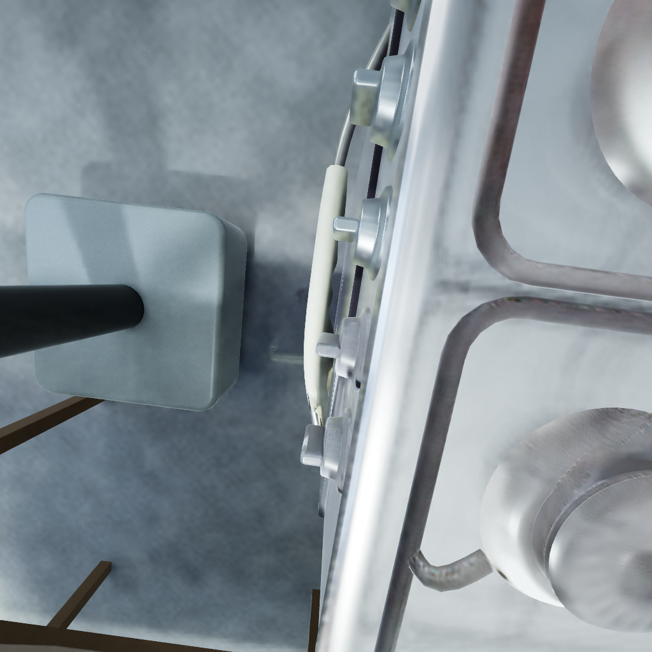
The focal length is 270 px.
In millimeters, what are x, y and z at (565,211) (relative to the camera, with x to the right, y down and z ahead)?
(106, -51, 120)

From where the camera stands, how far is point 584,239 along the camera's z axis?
12.2cm

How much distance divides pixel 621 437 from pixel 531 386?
44mm

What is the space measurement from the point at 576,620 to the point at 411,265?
0.222m

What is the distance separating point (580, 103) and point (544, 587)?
8.94 inches

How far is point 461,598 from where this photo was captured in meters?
0.153

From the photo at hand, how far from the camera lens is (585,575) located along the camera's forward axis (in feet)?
0.388

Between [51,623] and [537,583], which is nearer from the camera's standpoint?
[537,583]

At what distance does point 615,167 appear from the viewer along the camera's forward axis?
0.116 m

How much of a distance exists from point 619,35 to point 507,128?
77 millimetres

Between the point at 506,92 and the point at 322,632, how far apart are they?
0.269 metres

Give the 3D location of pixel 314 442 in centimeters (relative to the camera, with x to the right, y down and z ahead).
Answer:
(-0.8, 7.6, 17.8)

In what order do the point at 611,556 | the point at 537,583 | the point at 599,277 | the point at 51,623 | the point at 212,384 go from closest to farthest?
the point at 599,277
the point at 611,556
the point at 537,583
the point at 212,384
the point at 51,623

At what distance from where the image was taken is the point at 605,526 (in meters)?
0.114

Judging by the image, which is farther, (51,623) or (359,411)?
(51,623)

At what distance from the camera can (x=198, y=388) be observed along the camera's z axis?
812mm

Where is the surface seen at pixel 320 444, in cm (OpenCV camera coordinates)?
(-0.4, 7.7, 17.7)

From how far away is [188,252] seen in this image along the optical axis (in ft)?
2.455

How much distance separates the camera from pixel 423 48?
0.366 feet

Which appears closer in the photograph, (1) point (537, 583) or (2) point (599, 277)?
(2) point (599, 277)

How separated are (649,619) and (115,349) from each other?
1025mm

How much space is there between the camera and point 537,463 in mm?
132

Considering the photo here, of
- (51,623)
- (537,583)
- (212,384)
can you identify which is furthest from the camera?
(51,623)
